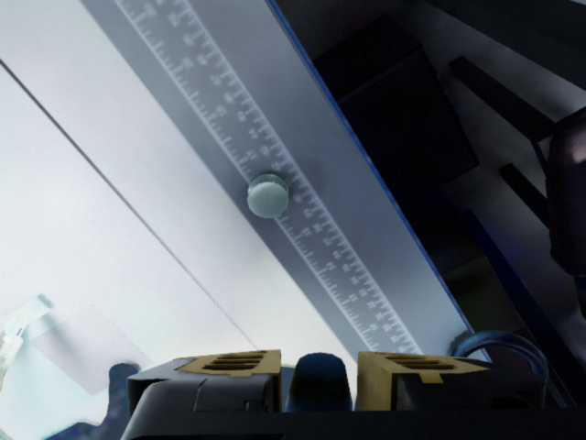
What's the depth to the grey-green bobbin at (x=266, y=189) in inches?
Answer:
Roughly 10.2 inches from the viewpoint.
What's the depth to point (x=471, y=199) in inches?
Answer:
Roughly 43.0 inches from the viewpoint.
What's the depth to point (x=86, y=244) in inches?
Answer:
Roughly 11.0 inches from the viewpoint.
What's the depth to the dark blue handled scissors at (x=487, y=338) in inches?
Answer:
Roughly 12.2 inches from the viewpoint.
